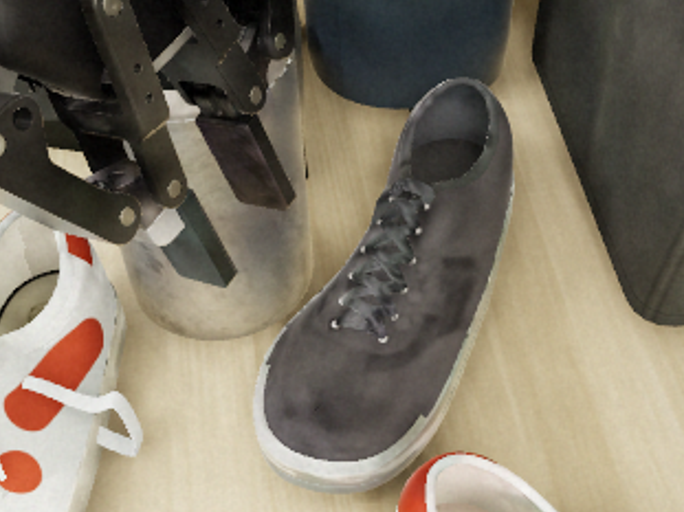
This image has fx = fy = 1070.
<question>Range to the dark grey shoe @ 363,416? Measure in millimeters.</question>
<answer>490 mm</answer>
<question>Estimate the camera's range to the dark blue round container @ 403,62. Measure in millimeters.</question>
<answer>646 mm</answer>
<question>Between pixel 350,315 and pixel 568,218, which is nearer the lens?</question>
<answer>pixel 350,315</answer>
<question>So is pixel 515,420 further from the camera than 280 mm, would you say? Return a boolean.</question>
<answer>true</answer>
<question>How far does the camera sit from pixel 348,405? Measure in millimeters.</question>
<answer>492 mm</answer>
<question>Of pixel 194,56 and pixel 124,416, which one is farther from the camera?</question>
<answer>pixel 124,416</answer>
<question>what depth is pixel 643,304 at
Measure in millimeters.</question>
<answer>552 mm</answer>
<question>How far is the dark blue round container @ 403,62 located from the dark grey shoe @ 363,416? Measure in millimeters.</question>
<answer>247 mm</answer>
